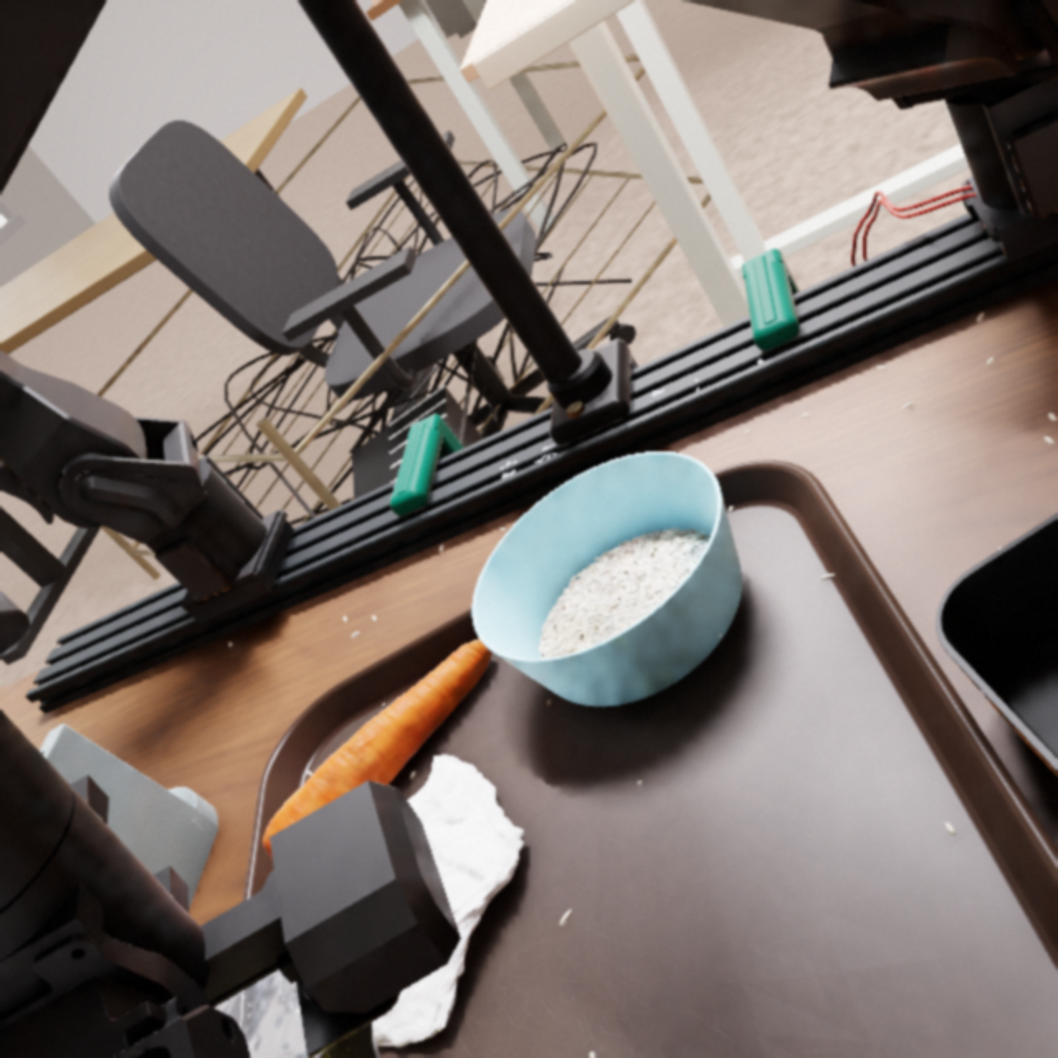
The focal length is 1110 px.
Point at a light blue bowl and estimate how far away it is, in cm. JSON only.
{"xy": [518, 610], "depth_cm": 50.3}
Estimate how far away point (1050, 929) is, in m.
0.300
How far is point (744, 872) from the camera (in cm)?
36.9
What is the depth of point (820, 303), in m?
0.573
